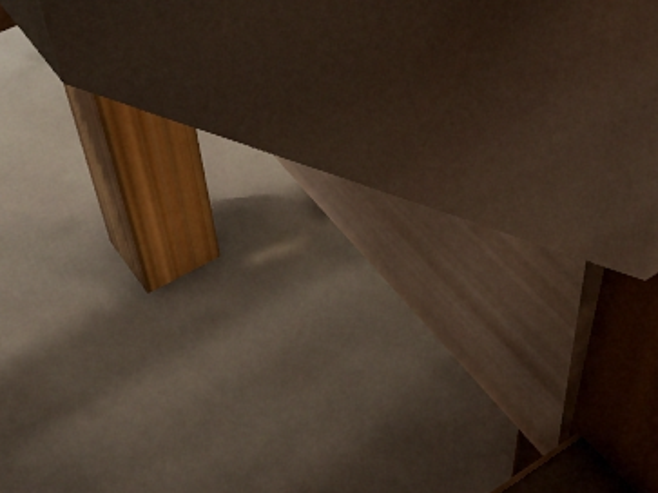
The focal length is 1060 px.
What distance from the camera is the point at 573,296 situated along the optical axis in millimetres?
177

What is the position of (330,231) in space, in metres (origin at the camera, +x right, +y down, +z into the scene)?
(0.001, -0.008, 0.557)

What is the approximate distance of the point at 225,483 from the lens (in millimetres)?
465

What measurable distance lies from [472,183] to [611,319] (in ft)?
0.28

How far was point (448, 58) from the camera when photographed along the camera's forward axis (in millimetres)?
89

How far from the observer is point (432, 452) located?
469 mm

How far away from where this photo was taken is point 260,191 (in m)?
0.58

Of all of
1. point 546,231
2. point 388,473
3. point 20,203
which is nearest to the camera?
point 546,231

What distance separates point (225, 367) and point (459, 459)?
11.8 cm

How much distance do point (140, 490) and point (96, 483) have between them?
20 millimetres

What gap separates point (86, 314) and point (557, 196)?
44.1 cm

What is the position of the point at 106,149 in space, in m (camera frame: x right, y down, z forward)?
(-0.097, -0.043, 0.465)

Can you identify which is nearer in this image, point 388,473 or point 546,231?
point 546,231

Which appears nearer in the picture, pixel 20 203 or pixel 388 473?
pixel 388 473

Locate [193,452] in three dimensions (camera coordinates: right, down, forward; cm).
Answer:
(-5.9, 9.0, 47.6)

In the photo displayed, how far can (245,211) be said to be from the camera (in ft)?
1.87

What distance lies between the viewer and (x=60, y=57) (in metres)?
0.07

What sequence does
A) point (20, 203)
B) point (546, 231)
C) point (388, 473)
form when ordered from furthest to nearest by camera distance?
point (20, 203), point (388, 473), point (546, 231)

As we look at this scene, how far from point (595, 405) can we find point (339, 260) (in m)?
0.35

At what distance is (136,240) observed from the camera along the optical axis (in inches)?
19.93

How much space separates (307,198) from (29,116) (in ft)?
0.59

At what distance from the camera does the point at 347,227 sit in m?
0.26
